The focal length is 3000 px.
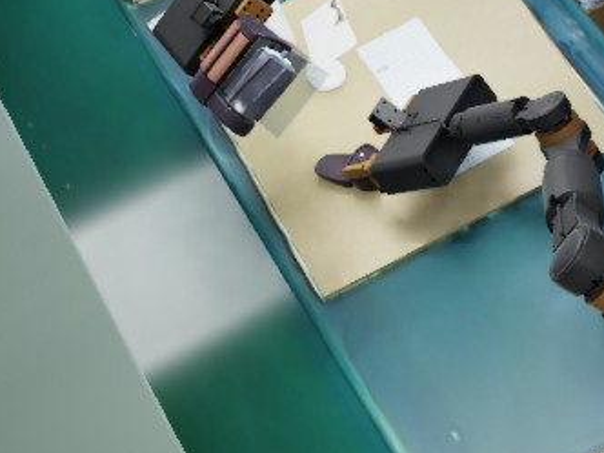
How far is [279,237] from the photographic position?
135.25 inches

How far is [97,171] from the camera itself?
144.13 inches

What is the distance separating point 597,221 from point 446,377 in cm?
27.5

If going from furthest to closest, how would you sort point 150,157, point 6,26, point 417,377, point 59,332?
point 6,26
point 150,157
point 417,377
point 59,332

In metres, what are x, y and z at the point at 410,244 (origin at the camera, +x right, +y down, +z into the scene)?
(0.121, 0.020, 3.342)

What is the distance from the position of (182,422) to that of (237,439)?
0.08 metres

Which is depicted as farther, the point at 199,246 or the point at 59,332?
the point at 199,246

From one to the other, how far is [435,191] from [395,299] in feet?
0.53

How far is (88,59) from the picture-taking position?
12.591ft

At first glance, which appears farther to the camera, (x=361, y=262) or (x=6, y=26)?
(x=6, y=26)

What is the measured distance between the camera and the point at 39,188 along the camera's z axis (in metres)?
2.59

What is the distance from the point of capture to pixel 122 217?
3580 mm

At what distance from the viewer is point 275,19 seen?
11.782 feet

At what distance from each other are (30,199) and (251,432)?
72.2cm

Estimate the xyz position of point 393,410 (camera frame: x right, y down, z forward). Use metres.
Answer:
(0.097, 0.194, 3.167)

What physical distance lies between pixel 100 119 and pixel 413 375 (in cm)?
71.7

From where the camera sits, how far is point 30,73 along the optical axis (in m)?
3.86

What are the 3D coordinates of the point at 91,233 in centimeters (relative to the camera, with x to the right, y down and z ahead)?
(-25.0, 0.9, 357.7)

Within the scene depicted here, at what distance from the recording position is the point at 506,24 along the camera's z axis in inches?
140.45

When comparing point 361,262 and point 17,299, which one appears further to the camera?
point 361,262

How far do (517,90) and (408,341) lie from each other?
0.39 metres

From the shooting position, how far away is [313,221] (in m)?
3.43

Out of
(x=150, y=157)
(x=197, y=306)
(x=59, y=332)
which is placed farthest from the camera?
(x=150, y=157)
